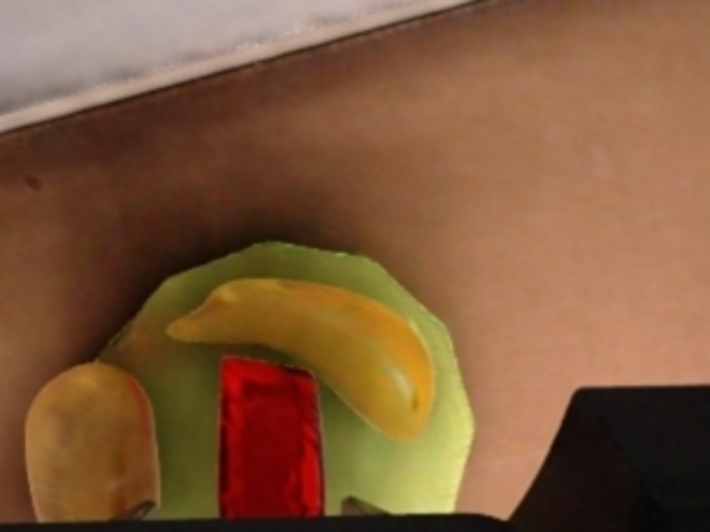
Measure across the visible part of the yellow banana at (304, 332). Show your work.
True size ~ 5.4 cm
Opposite edges: (213, 291), (433, 392)
Size in the image = sqrt((433 - 213)**2 + (392 - 291)**2) = 242 px
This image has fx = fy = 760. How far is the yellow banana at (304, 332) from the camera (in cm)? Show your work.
Depth = focal length * true size / size in the image = 760 * 5.4 / 242 = 17.0 cm
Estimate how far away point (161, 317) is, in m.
0.180
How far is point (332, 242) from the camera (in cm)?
18.6
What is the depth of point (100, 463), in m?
0.161
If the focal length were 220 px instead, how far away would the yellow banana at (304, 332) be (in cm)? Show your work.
Depth = focal length * true size / size in the image = 220 * 5.4 / 242 = 4.9 cm
